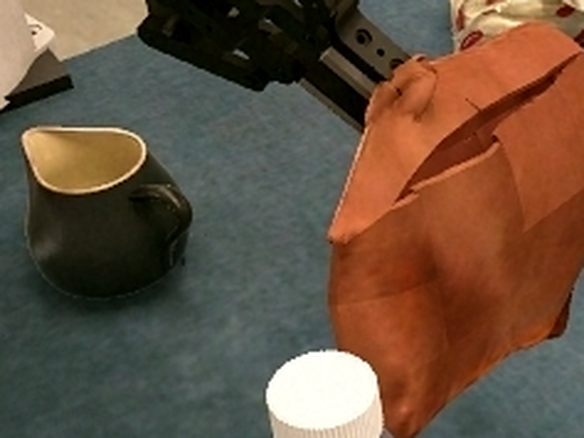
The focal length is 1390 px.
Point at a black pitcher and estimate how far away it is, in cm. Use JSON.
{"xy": [102, 237], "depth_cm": 73.6}
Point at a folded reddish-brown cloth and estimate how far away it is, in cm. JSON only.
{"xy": [434, 166], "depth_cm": 49.3}
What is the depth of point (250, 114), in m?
0.90
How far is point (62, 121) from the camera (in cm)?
92.2
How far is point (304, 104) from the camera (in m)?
0.90
